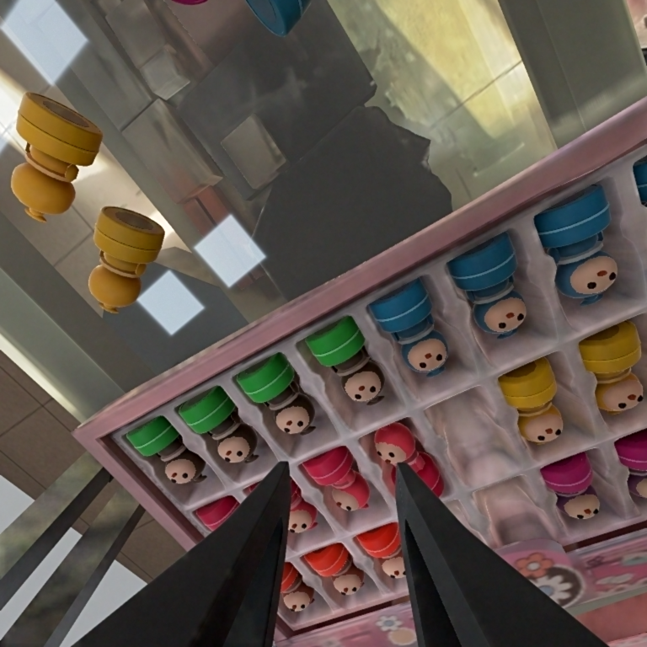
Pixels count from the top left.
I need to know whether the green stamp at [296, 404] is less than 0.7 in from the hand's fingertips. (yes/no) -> No
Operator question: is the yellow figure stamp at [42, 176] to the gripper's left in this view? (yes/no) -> Yes
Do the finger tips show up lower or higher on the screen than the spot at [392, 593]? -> Higher
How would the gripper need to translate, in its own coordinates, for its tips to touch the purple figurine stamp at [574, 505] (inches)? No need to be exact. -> right: 4, down: 2 and forward: 1
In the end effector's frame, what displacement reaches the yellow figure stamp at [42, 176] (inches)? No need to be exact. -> left: 4, up: 4 and forward: 2
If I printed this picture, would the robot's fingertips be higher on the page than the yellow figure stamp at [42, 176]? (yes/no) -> No
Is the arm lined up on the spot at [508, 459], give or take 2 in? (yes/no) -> No
